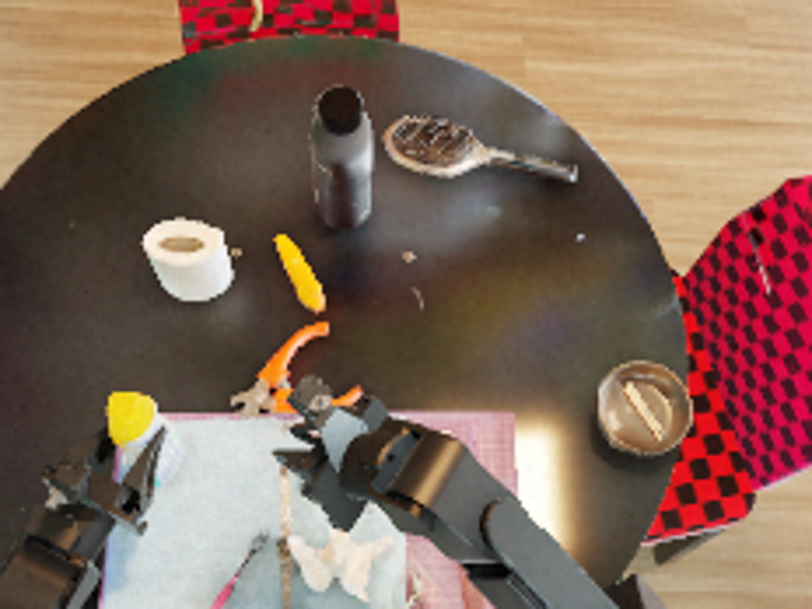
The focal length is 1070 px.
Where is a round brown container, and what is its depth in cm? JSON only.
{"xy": [663, 407], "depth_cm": 122.8}
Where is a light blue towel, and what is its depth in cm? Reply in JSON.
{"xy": [159, 586], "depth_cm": 113.2}
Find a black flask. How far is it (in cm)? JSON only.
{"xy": [337, 204], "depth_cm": 126.1}
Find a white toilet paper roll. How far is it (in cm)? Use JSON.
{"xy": [197, 246], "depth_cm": 121.6}
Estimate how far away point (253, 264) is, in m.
1.298
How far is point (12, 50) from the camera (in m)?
2.302
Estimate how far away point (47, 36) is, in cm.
232.1
